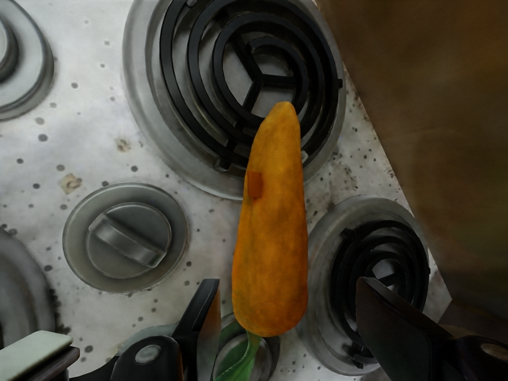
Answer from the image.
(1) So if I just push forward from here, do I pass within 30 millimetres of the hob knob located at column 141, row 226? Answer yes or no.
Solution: No.
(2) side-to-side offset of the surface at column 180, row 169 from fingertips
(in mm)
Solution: Left by 50 millimetres.
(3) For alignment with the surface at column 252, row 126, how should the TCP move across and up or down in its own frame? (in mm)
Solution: Left by 14 millimetres, up by 77 millimetres.
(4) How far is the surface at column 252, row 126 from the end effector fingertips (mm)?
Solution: 83 millimetres.
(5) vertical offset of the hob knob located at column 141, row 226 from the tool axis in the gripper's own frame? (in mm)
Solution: Up by 27 millimetres.
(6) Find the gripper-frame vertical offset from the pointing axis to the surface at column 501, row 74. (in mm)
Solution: Up by 99 millimetres.
